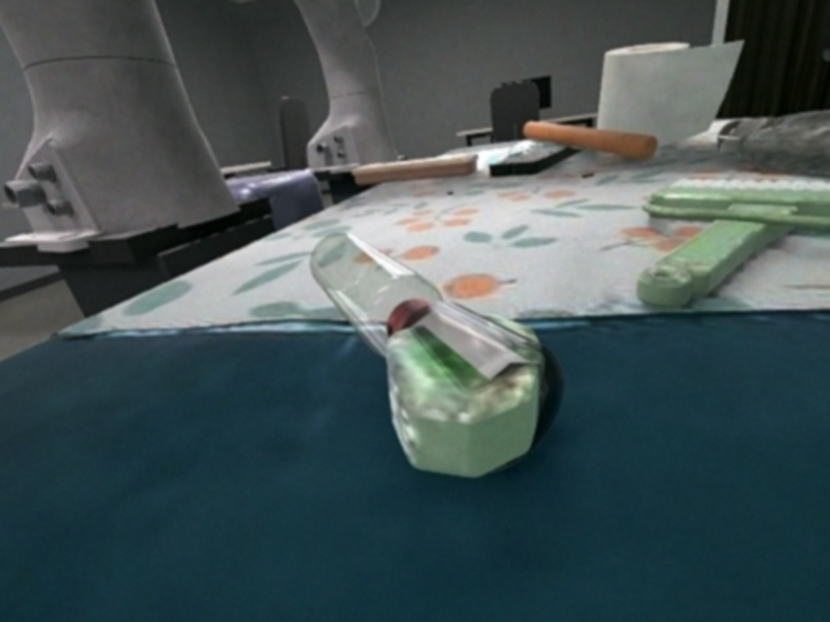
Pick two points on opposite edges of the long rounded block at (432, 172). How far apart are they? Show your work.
Actual size ≈ 19.3 cm
Edge pixels: (354, 181), (476, 167)
Size in pixels = √((476 - 354)² + (181 - 167)²) = 123 px
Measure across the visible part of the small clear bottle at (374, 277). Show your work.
Actual size ≈ 2.4 cm
Edge pixels: (340, 311), (393, 259)
Size in pixels = √((393 - 340)² + (311 - 259)²) = 74 px
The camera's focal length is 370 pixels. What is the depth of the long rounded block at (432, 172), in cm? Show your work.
Distance from the camera = focal length · actual size / size in pixels = 370 · 19.3 / 123 = 58.1 cm
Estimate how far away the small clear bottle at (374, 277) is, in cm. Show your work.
Distance from the camera = focal length · actual size / size in pixels = 370 · 2.4 / 74 = 12.0 cm
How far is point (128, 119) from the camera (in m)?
0.310
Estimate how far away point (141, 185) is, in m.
0.319
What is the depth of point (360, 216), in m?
0.339
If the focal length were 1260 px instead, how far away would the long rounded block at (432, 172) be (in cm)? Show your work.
Distance from the camera = focal length · actual size / size in pixels = 1260 · 19.3 / 123 = 197.7 cm
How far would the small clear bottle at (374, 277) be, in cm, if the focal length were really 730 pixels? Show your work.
Distance from the camera = focal length · actual size / size in pixels = 730 · 2.4 / 74 = 23.7 cm
